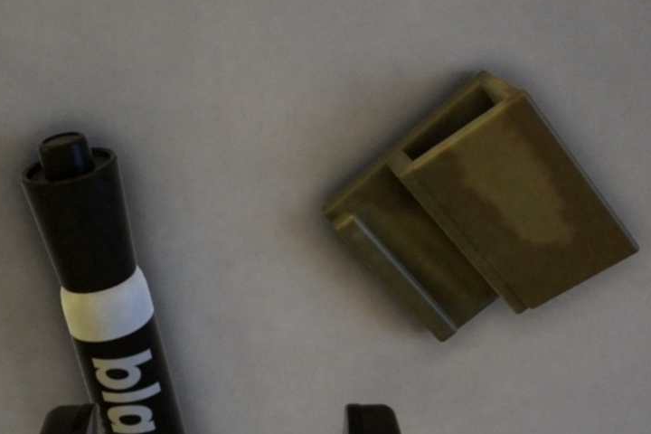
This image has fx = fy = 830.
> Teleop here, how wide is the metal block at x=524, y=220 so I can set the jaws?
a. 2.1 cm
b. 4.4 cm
b
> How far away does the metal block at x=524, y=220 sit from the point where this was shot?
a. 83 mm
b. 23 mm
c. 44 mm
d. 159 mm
d
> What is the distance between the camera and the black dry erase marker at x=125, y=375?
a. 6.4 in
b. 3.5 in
a
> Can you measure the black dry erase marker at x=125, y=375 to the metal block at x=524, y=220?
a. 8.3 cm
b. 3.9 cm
a
